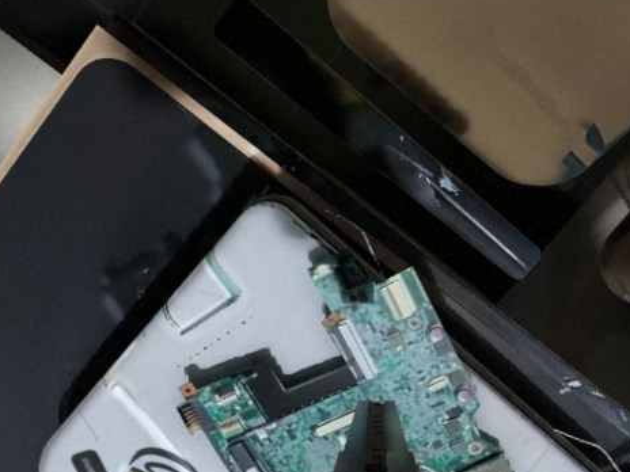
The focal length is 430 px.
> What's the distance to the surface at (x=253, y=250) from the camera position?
About 20.0 centimeters.
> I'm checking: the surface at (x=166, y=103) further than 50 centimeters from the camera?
No.
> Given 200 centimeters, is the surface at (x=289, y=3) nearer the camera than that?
Yes.
